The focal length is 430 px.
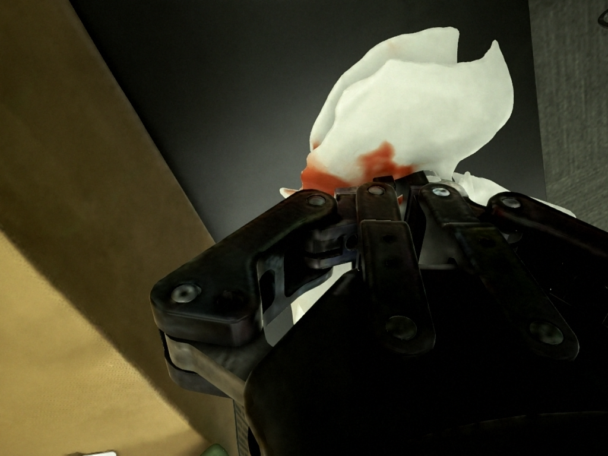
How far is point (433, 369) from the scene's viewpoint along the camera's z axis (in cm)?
7.9

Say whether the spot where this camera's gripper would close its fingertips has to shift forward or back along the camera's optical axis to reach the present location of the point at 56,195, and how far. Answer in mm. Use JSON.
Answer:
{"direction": "forward", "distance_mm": 25}

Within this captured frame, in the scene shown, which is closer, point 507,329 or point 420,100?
point 507,329

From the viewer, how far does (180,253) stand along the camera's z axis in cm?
33.2

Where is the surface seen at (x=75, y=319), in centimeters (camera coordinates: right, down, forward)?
(-9.3, 3.8, 17.7)

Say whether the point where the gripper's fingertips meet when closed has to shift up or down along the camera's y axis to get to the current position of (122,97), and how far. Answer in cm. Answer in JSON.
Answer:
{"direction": "up", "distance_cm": 8.0}

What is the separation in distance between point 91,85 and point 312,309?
27.6 cm

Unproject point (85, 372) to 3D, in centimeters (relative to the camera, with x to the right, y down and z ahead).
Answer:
(-9.8, 6.5, 19.4)

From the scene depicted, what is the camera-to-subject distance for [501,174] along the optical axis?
0.526 metres

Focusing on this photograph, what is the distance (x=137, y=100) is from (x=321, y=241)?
0.325 metres

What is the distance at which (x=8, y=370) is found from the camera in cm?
18.3

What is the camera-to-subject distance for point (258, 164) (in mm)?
446

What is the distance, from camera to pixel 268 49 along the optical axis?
38.7 centimetres

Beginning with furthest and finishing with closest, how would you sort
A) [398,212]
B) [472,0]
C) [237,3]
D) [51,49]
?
1. [472,0]
2. [237,3]
3. [51,49]
4. [398,212]

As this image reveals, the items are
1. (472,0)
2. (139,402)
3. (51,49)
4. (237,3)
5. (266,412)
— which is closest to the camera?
(266,412)

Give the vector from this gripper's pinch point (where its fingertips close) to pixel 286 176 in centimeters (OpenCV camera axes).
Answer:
(-5.0, -3.0, 28.9)

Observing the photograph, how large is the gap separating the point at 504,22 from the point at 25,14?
405 mm

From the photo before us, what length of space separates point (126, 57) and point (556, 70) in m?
1.321

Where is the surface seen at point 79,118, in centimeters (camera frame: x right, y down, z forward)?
(-13.2, -6.5, 25.5)

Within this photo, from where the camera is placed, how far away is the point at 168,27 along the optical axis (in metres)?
0.360

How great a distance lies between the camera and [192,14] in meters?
0.358

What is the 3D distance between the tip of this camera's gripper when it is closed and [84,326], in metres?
0.140

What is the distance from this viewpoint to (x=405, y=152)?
0.433 ft

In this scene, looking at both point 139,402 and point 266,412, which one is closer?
point 266,412

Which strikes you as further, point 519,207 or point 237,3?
point 237,3

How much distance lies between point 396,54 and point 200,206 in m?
0.345

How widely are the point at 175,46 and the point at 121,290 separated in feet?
0.790
